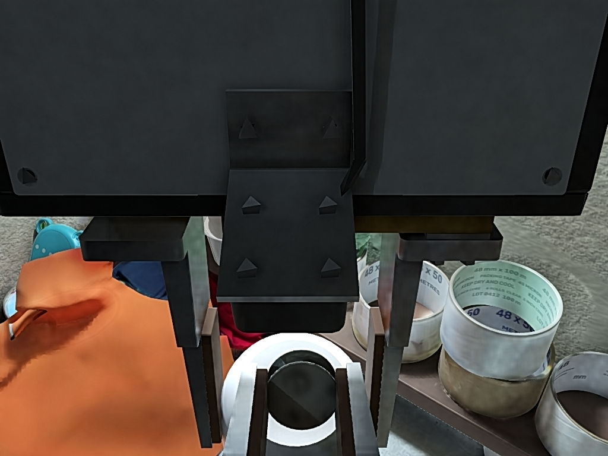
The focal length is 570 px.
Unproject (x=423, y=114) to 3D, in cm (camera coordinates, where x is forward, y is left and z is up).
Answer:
(12.5, -2.6, 2.5)

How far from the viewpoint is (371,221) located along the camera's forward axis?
0.465 ft

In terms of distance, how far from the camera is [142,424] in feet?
1.588

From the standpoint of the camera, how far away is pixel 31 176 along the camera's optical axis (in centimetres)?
13.1

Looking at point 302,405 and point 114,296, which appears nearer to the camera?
point 302,405

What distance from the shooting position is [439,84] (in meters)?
0.121

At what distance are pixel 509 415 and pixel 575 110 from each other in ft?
1.200

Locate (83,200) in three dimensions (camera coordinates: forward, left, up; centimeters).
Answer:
(13.4, 5.2, 0.7)

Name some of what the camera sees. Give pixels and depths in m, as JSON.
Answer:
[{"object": "small disc", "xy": [288, 382], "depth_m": 0.152}, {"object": "brown tape core", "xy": [472, 385], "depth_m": 0.426}]

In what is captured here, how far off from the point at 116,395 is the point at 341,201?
44.1cm

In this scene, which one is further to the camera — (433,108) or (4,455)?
(4,455)

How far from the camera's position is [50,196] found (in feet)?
0.437

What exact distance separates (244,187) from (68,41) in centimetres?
4.7

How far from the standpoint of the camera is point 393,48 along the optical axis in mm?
118

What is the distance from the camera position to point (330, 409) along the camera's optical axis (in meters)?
0.154

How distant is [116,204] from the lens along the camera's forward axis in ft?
0.440

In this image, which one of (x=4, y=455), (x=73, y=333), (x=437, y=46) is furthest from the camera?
(x=73, y=333)

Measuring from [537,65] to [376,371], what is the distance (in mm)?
101
